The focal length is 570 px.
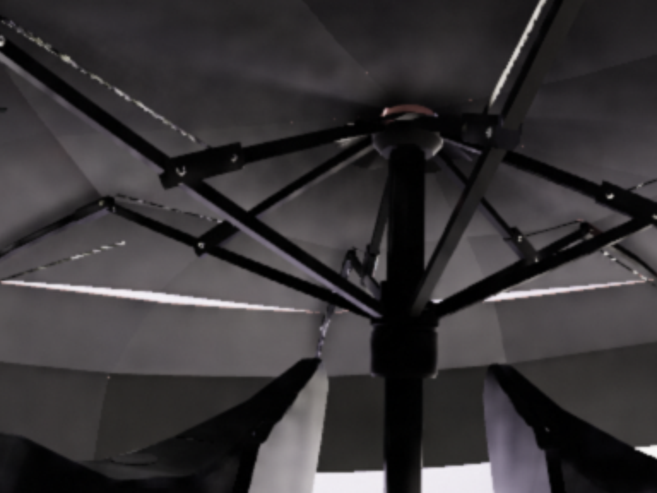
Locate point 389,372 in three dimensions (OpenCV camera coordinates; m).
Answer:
(0.014, 0.030, 0.132)

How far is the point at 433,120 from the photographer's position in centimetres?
12.2

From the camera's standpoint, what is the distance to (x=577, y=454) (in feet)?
0.255

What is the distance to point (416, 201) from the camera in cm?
14.4

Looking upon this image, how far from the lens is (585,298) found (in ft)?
1.050

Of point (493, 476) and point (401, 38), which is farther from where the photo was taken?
point (493, 476)

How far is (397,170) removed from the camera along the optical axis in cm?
14.6

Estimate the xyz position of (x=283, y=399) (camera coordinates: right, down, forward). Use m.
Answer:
(-0.009, 0.030, 0.111)

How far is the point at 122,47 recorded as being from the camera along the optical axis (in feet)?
0.349

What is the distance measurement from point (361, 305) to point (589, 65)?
2.91 inches

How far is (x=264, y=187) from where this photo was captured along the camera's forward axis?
0.633ft

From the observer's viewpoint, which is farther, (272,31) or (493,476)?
(493,476)

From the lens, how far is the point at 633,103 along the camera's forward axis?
4.55 inches

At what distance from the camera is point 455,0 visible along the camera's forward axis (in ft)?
0.295

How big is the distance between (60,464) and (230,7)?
3.14 inches

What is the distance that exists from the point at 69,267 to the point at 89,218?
0.234 feet

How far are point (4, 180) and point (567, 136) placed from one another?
16.8 centimetres

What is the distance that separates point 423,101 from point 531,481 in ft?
0.310

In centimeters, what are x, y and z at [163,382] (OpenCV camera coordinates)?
(-12.4, 9.9, 40.8)

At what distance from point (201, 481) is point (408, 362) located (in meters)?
0.072
